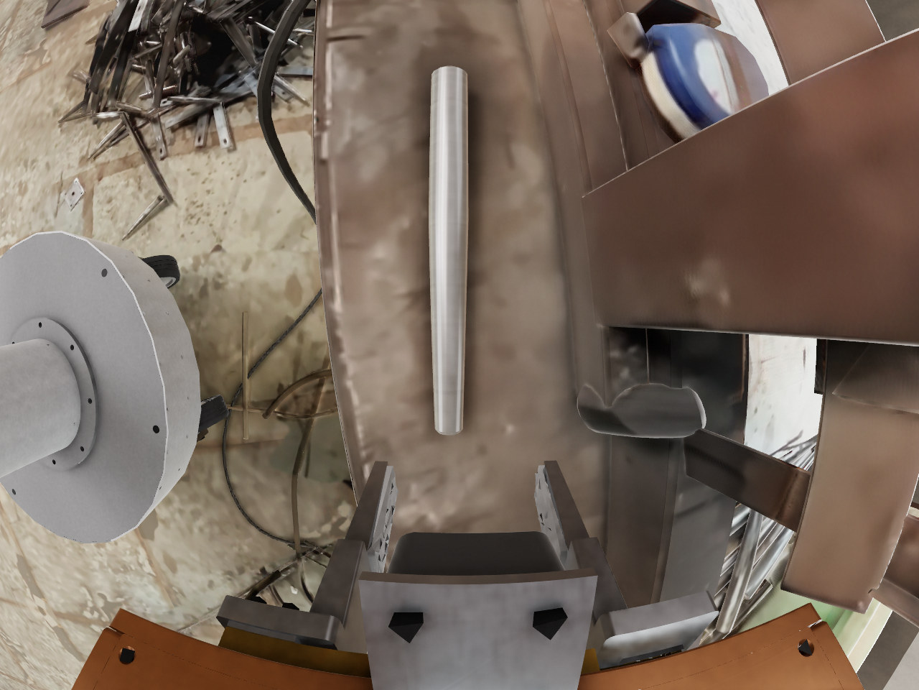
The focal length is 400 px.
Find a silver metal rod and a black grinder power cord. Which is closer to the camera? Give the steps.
Silver metal rod: at (449, 239), depth: about 14.2 cm
Black grinder power cord: at (290, 177), depth: about 26.1 cm
Compare the depths: 14.2 < 26.1
Closer to the camera: silver metal rod
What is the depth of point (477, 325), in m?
0.164
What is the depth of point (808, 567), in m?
0.068
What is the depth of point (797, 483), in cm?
8.2
